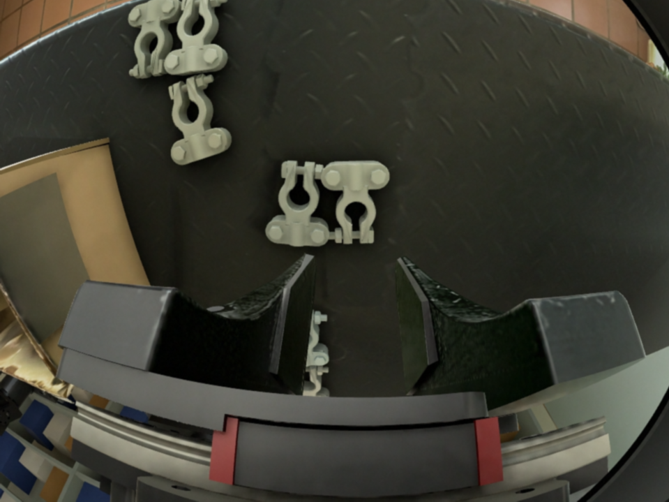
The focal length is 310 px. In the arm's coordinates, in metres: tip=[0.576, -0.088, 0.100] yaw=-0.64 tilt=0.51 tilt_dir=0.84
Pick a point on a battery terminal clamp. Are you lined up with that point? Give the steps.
Battery terminal clamp: at (162, 11)
Where the gripper would land: (348, 198)
Error right in the image ≈ -0.138 m
Error up in the image ≈ 0.152 m
Image right, in the arm's axes = (cos(yaw), sin(yaw)) = (cos(-0.64), sin(-0.64)) = (0.802, -0.597)
Image up, in the arm's axes = (-sin(yaw), cos(yaw)) = (0.597, 0.802)
Move = error right × image right + error up × image up = -0.138 × (0.802, -0.597) + 0.152 × (0.597, 0.802) = (-0.020, 0.204) m
Target = tip + move = (0.576, -0.088) + (-0.020, 0.204) = (0.556, 0.116) m
Distance to move = √((-0.020)² + 0.204²) = 0.205 m
Lined up (within 0.02 m)? 0.205 ≥ 0.02, so no
